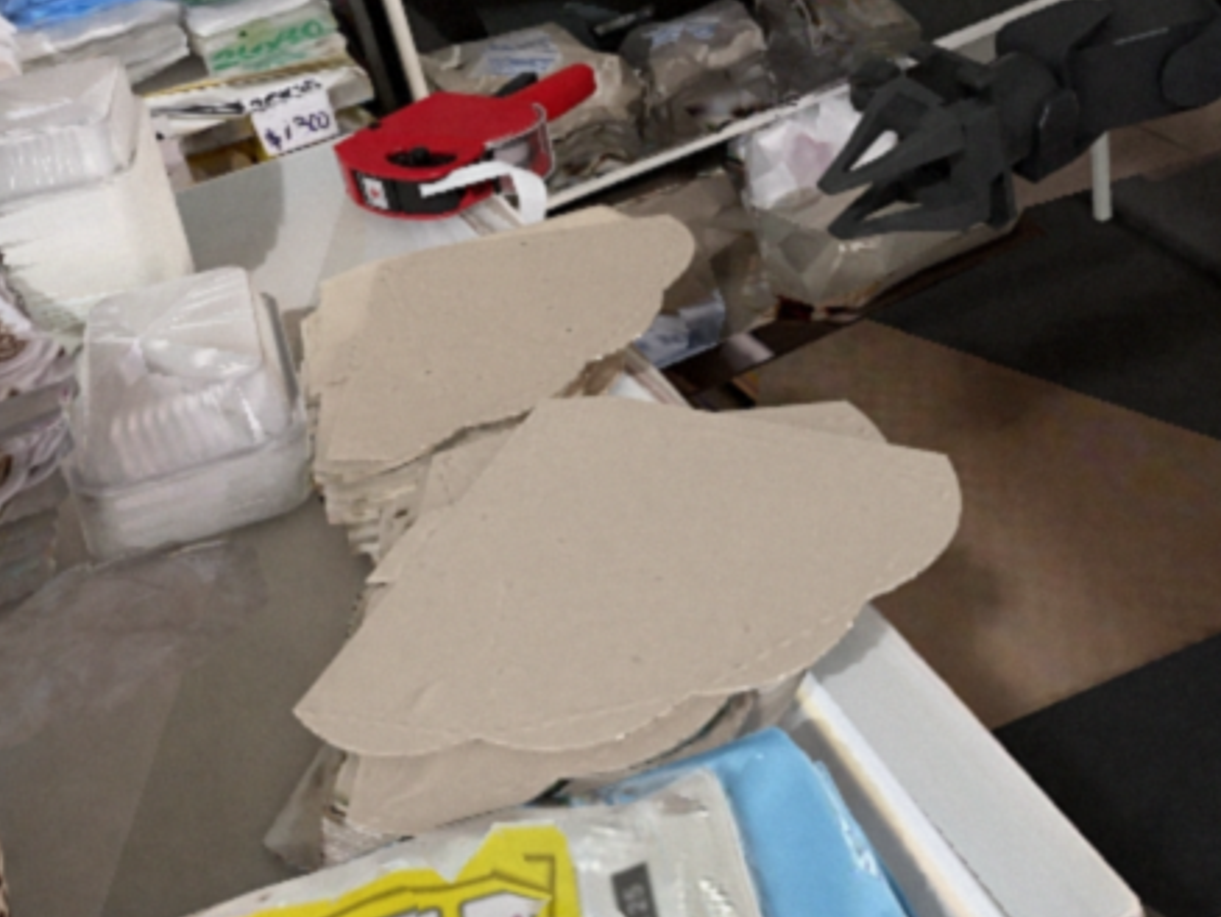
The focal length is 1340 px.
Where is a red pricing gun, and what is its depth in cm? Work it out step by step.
Location: (400, 137)
Edges: (345, 190), (579, 105)
Size in the image = √((579 − 345)² + (190 − 105)²) = 249 px
Actual size ≈ 21.8 cm
Depth = focal length × actual size ÷ size in the image = 1340 × 21.8 ÷ 249 = 117.3 cm
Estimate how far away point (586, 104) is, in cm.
174.3
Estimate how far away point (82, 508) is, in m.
0.762
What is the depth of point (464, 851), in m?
0.460
